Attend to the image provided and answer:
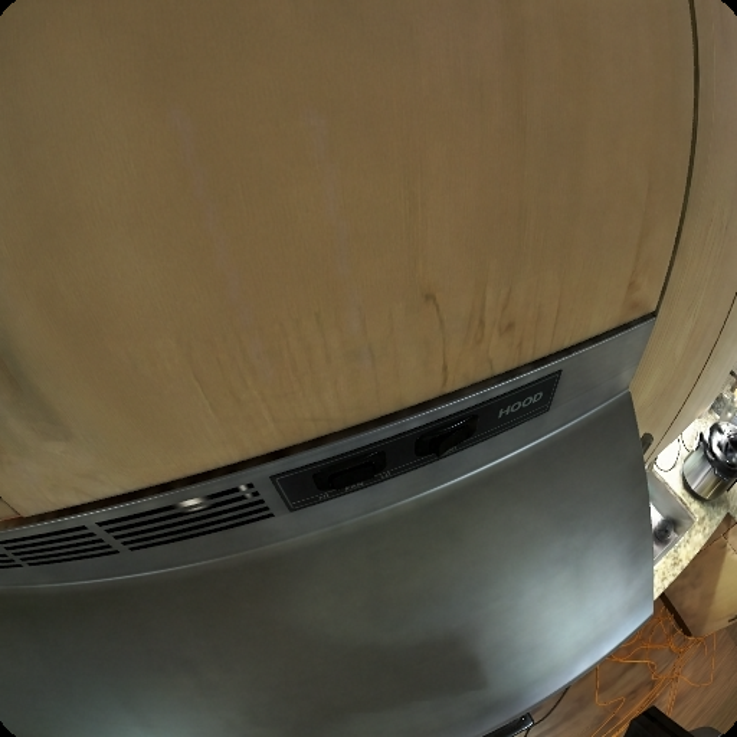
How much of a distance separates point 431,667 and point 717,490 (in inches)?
56.63

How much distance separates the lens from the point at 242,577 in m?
0.151

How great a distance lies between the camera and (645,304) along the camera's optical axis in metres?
0.165

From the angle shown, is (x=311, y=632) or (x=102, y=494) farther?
(x=311, y=632)

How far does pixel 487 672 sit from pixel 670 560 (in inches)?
48.25

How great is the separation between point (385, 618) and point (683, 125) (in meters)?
0.296

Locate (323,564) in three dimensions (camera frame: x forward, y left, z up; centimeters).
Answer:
(15.8, 2.3, -9.9)

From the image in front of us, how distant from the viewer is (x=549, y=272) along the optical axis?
0.122 metres

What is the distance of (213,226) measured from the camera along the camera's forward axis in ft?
0.250

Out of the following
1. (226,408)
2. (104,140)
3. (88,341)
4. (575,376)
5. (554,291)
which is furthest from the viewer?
(575,376)

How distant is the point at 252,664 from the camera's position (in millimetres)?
129

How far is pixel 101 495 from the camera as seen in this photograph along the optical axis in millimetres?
111

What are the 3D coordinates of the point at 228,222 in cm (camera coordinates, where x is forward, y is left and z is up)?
(7.7, 3.5, 3.6)

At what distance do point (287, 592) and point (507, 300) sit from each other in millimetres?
169

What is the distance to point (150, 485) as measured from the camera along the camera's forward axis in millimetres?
117

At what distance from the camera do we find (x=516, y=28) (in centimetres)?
6.2

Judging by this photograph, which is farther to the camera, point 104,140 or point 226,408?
point 226,408
